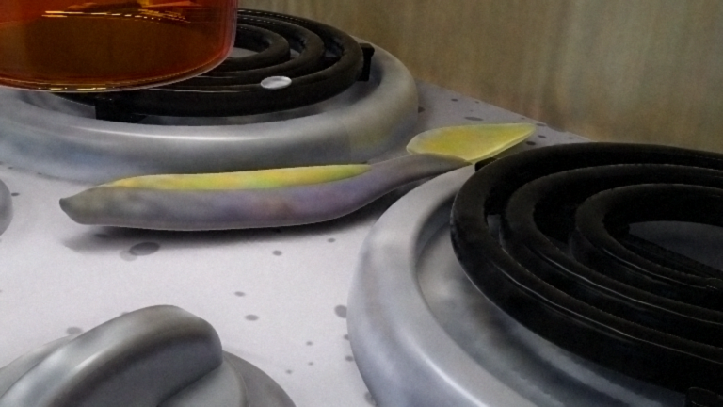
| 3D dist pixel (159,387) to pixel (271,207) | 7 centimetres. |
| farther target (pixel (301,19), pixel (576,215)) | Pixel (301,19). |
| farther item, pixel (177,115) vs pixel (271,207) | Pixel (177,115). |
| pixel (162,358) vs pixel (512,263) farther | Pixel (512,263). |
| pixel (177,115) distance from pixel (301,19) | 9 centimetres. |
| pixel (576,215)–pixel (162,358) distance | 9 centimetres. |
